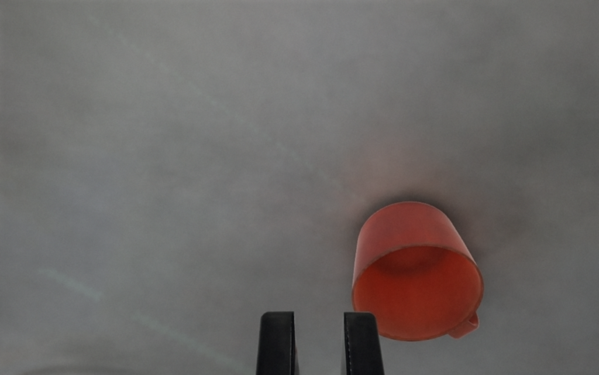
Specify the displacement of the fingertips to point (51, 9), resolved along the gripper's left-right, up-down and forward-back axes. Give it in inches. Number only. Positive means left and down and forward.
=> (+4.0, -1.1, +6.2)
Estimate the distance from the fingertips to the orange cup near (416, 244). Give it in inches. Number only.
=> 5.7
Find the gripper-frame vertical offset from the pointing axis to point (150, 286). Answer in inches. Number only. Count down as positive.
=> +4.6
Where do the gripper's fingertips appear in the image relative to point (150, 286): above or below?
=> below
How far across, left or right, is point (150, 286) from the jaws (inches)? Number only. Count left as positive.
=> +3.1
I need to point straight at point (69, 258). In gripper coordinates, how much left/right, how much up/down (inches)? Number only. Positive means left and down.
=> (+4.6, +3.9)
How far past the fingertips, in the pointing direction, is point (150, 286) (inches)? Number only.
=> 6.7
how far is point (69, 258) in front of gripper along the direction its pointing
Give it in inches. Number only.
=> 6.6
